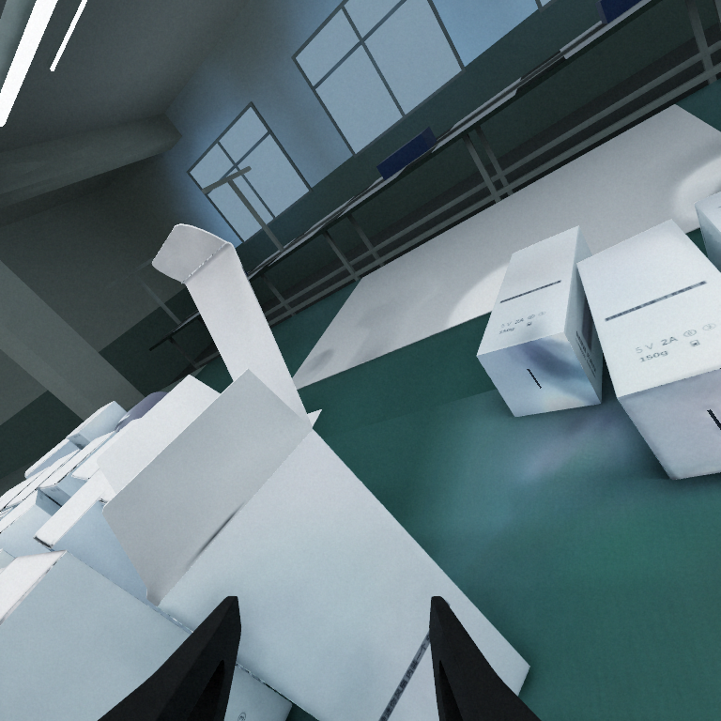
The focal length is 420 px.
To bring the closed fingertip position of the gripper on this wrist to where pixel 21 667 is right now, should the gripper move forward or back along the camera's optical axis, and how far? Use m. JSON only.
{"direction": "forward", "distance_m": 0.065}

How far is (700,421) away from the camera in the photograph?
0.707 ft

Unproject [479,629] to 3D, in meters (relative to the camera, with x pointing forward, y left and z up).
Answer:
(0.191, -0.054, -0.122)

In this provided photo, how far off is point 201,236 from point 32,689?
0.218 metres

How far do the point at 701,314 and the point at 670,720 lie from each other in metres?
0.190

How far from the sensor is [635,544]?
0.228 m

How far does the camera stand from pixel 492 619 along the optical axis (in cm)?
24.2

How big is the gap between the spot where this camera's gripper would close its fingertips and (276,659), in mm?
35

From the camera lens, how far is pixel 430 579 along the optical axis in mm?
176

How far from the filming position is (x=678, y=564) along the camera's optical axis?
0.686 ft

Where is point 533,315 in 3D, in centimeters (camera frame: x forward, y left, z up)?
(33.0, -13.6, 3.5)

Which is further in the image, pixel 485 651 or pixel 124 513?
pixel 485 651

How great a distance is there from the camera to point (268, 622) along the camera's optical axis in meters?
0.137

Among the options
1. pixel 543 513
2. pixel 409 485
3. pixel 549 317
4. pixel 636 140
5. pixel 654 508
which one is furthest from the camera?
pixel 636 140

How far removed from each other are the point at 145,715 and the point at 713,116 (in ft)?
2.805

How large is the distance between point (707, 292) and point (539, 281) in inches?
5.50

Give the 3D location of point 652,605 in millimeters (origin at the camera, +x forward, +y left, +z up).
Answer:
(202, -141, -118)

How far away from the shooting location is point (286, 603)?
0.140 m

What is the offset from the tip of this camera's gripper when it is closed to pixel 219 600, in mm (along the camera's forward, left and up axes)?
(6, 36, 0)

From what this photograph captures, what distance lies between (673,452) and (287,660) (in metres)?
0.222

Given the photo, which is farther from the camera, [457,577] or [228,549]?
[457,577]

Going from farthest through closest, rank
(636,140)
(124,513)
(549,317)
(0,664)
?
(636,140)
(549,317)
(0,664)
(124,513)

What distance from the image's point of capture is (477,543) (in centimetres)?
28.7

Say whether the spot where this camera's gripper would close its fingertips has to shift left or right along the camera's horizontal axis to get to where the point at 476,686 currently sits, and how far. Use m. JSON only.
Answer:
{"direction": "right", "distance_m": 0.031}

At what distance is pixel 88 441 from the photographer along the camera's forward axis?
64.3 cm

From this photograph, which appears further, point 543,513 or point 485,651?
point 543,513

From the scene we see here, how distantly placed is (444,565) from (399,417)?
201mm
